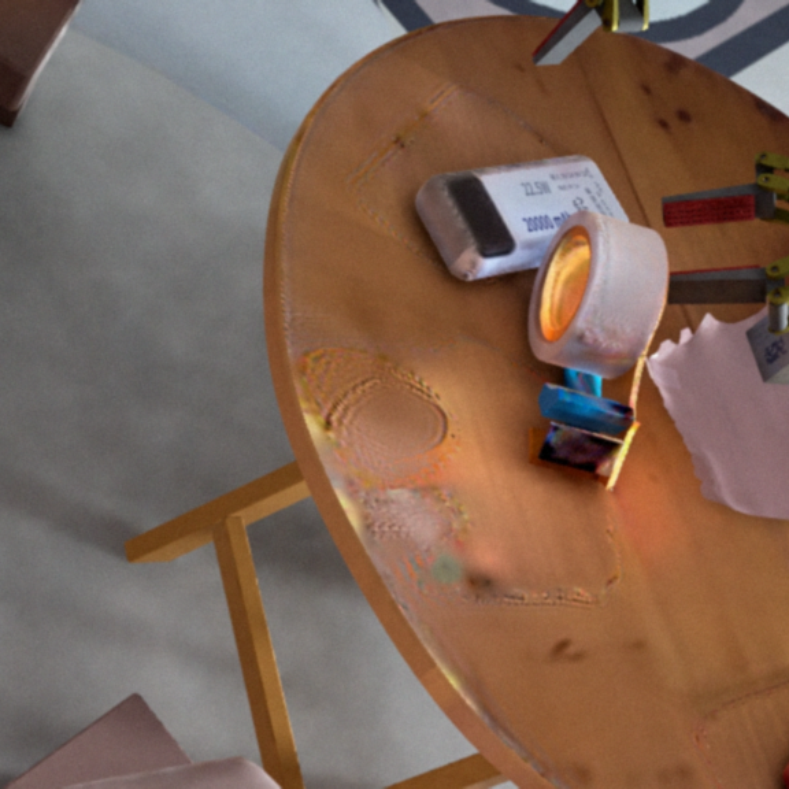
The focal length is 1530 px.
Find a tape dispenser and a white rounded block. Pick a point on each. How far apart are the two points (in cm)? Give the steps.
Tape dispenser: at (577, 295), depth: about 96.7 cm
White rounded block: at (514, 203), depth: about 97.9 cm
Offset in the image plane: about 7.1 cm
Depth offset = 97.9 - 96.7 = 1.2 cm
Straight-line distance = sqrt(offset in the image plane^2 + depth offset^2) = sqrt(7.1^2 + 1.2^2) = 7.2 cm
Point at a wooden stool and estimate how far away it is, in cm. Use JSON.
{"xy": [26, 33], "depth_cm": 117.5}
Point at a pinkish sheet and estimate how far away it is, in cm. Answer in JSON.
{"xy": [729, 415], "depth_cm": 101.5}
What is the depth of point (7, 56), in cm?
115.4
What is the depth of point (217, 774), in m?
0.958
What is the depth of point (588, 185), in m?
1.024
